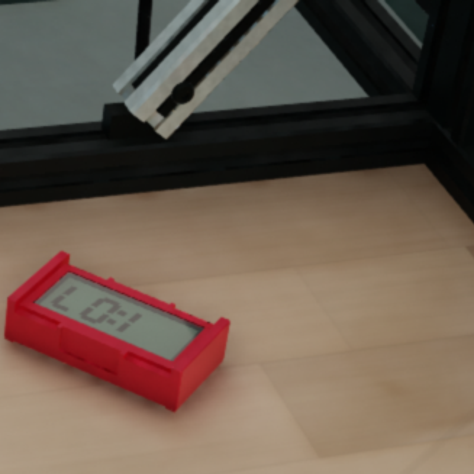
max dimension of the red digital timer @ (170, 358) (inches):
2.6
the red digital timer @ (170, 358) distance from lens (inches):
25.0
